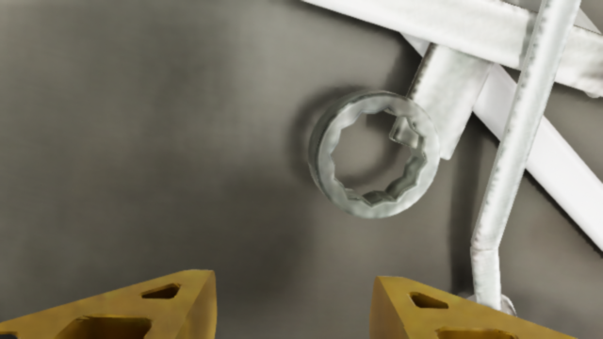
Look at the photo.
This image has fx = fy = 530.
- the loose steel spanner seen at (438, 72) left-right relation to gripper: right
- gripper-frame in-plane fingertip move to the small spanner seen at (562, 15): 69 millimetres right / 34 millimetres up
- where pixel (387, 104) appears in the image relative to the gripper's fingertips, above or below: above
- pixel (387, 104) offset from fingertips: 26 millimetres right / 9 millimetres up / 64 millimetres forward
